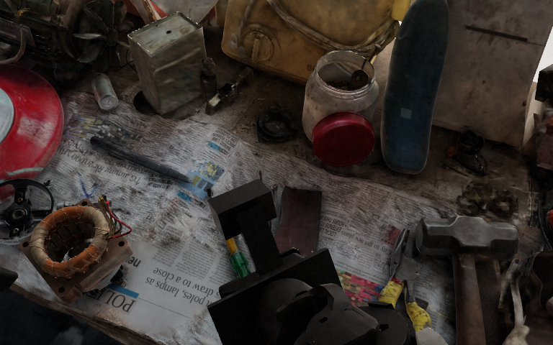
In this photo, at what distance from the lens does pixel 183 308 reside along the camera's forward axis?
474mm

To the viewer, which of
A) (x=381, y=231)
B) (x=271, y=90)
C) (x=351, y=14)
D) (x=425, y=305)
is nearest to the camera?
(x=425, y=305)

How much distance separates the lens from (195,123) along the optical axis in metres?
0.623

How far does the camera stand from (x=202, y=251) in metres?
0.512

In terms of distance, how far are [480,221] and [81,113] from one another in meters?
0.536

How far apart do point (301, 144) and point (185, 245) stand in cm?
20.7

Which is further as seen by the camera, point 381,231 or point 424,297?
point 381,231

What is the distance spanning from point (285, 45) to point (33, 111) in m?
0.344

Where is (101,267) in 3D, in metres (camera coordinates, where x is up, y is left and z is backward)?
(-0.087, 0.161, -0.413)

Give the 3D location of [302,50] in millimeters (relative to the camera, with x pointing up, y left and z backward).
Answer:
(171, -37, -626)

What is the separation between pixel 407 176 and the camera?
0.582 m

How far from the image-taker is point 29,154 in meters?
0.548

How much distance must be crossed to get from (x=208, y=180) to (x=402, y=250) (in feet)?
0.819

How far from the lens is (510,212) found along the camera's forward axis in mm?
555

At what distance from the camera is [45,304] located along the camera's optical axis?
47.9cm

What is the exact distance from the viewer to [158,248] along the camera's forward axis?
1.684ft

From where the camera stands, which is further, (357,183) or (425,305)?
(357,183)

